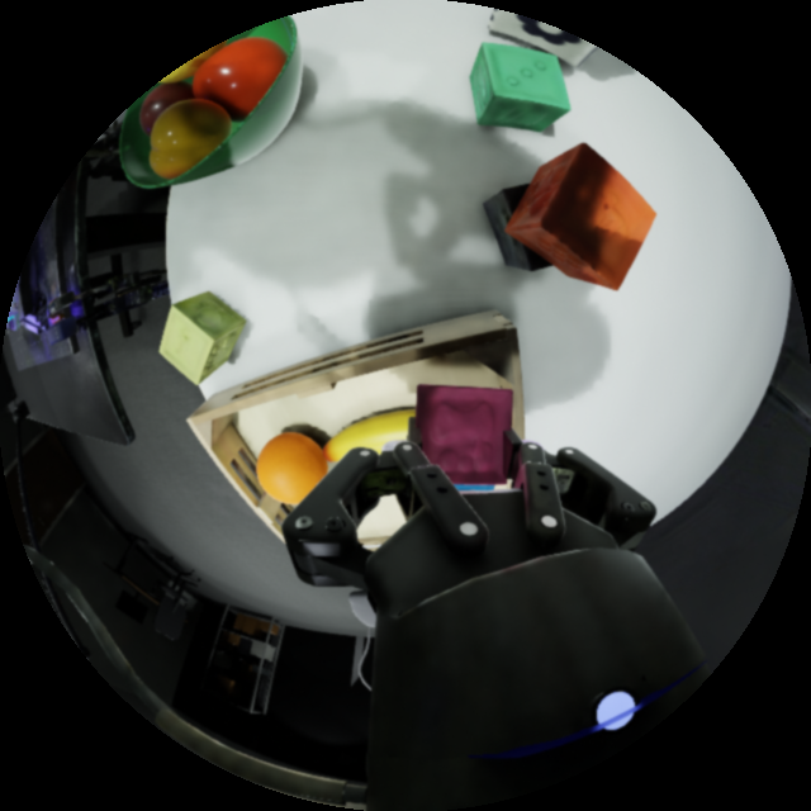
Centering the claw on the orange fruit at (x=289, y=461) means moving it five inches left and two inches down.
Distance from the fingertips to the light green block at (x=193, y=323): eight inches.
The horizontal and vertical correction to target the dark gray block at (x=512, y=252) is two inches right and five inches up.
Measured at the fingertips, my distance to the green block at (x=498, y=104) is nine inches.
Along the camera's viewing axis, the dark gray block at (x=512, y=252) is seven inches out.
